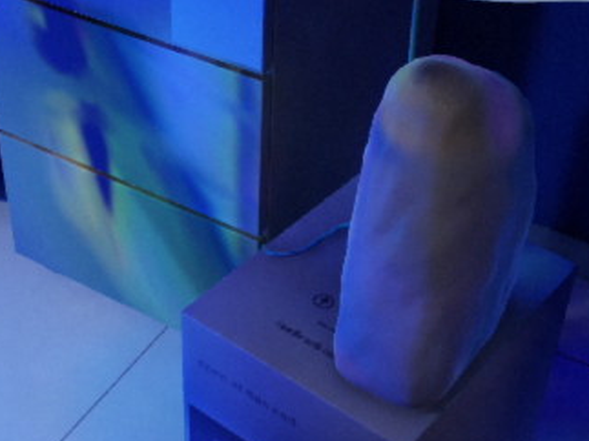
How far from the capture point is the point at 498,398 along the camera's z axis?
1048 mm

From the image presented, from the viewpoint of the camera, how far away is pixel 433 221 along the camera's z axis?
0.800 m

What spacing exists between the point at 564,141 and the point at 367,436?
673mm

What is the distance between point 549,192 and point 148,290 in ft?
1.836

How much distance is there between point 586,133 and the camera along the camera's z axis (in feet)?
4.689

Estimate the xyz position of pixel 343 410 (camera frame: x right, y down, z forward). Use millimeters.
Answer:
(40, 158, 918)

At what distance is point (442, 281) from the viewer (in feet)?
2.728

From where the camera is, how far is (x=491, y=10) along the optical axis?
55.21 inches

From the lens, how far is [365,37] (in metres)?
1.251

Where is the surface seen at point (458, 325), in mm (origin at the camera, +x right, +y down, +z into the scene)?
(128, 82, 873)

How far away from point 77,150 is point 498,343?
21.84 inches

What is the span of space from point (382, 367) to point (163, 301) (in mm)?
506

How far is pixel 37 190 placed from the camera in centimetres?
135.9

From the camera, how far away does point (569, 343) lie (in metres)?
1.453

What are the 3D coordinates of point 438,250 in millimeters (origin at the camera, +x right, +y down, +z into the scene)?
(105, 22, 811)

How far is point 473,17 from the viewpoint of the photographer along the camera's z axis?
4.663ft
